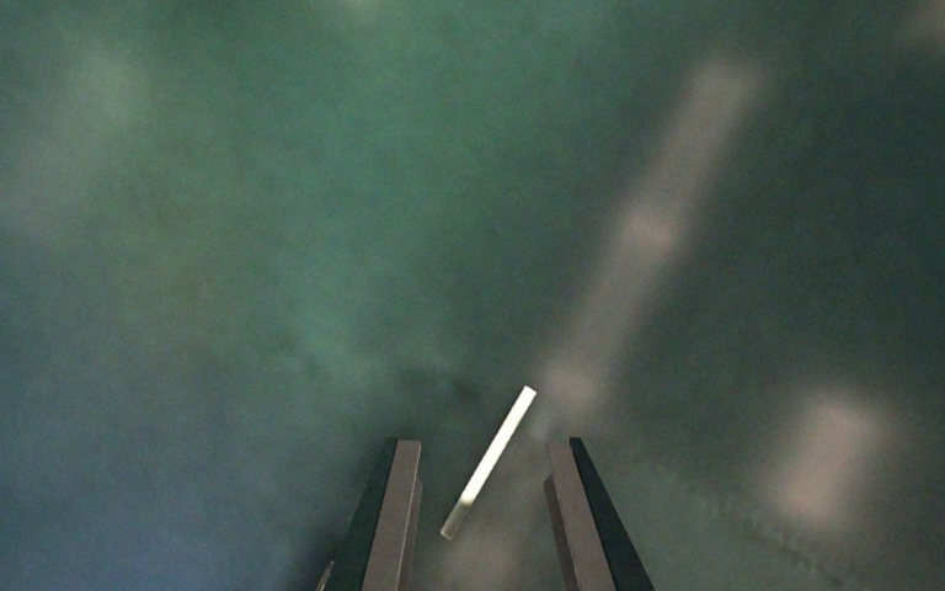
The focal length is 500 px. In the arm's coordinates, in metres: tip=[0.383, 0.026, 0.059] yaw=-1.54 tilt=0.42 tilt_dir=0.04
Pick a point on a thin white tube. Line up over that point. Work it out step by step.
Thin white tube: at (516, 413)
Going straight down, the gripper lands at: (482, 451)
Error right in the picture ≈ 0.013 m
Error up in the picture ≈ 0.016 m
Picture right, in the arm's axes = (cos(yaw), sin(yaw)) = (cos(-1.54), sin(-1.54)) = (0.031, -1.000)
Picture up, in the arm's axes = (-sin(yaw), cos(yaw)) = (1.000, 0.031)
Move = error right × picture right + error up × picture up = 0.013 × (0.031, -1.000) + 0.016 × (1.000, 0.031) = (0.016, -0.013) m
Goal = tip + move = (0.383, 0.026) + (0.016, -0.013) = (0.399, 0.013) m
Distance to move = √(0.016² + (-0.013)²) = 0.021 m
Lined up already (within 0.02 m)? 0.021 ≥ 0.02, so no
